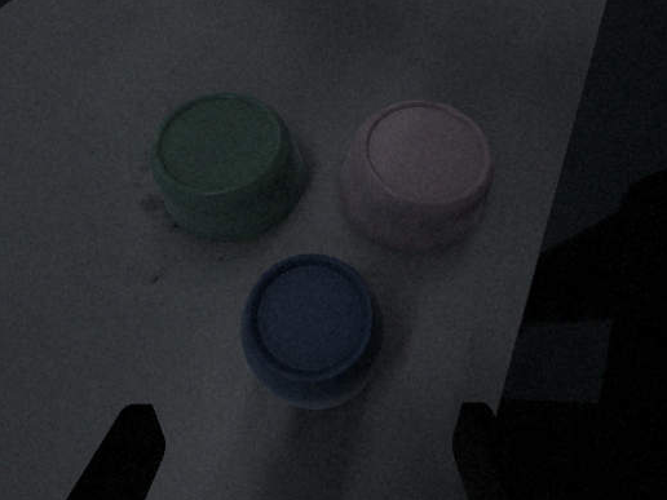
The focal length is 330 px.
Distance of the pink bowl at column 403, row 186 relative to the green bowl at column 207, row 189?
12.7 cm.
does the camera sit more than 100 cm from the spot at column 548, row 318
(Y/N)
N.
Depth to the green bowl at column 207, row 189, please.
21.2 cm.
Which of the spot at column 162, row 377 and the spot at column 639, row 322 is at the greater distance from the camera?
The spot at column 639, row 322.
